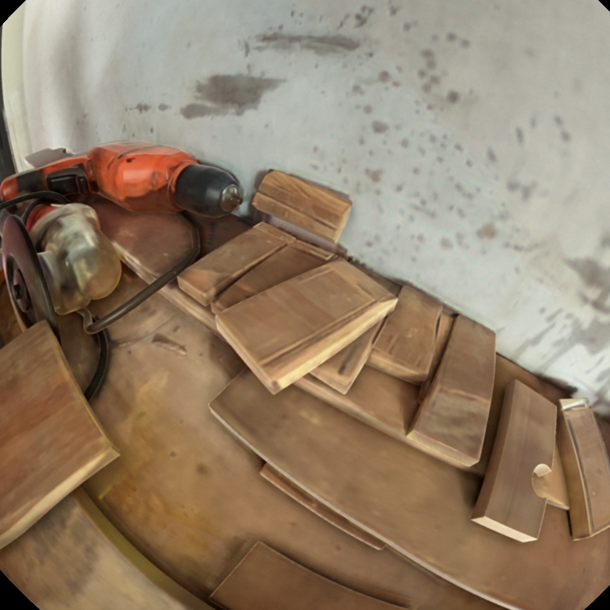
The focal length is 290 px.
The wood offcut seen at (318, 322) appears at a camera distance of 13.8 cm.
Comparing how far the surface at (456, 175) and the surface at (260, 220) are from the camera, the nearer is the surface at (456, 175).
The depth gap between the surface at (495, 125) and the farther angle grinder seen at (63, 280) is 4.1 cm.
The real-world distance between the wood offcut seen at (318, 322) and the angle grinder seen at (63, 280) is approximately 17.3 cm.
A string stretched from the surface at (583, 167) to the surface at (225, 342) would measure 25.1 cm.
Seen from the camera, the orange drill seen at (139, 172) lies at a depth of 19.9 cm.
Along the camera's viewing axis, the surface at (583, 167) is 8.5 cm out.
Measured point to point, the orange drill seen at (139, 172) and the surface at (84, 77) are 35.1 cm apart.
